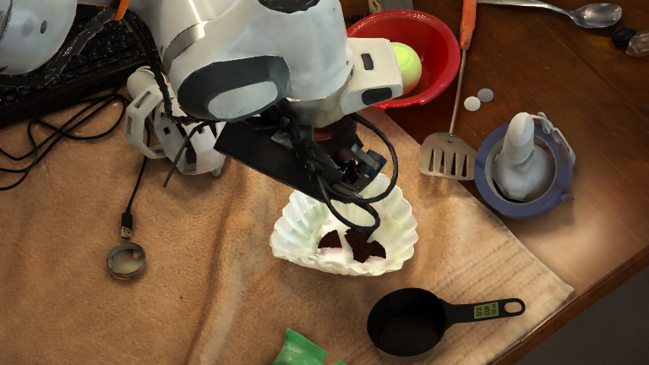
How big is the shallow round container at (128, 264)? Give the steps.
True size ~ 4.7 cm
Opposite edges: (106, 261), (146, 261)
Apparent size = 146 - 106 = 40 px
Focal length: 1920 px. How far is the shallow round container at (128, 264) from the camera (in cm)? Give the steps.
Depth = focal length * true size / apparent size = 1920 * 4.7 / 40 = 225.6 cm
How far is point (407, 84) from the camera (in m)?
2.237
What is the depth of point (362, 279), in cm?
213.7
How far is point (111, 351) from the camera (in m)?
2.126
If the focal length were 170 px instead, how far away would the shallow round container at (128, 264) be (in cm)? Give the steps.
Depth = focal length * true size / apparent size = 170 * 4.7 / 40 = 20.0 cm
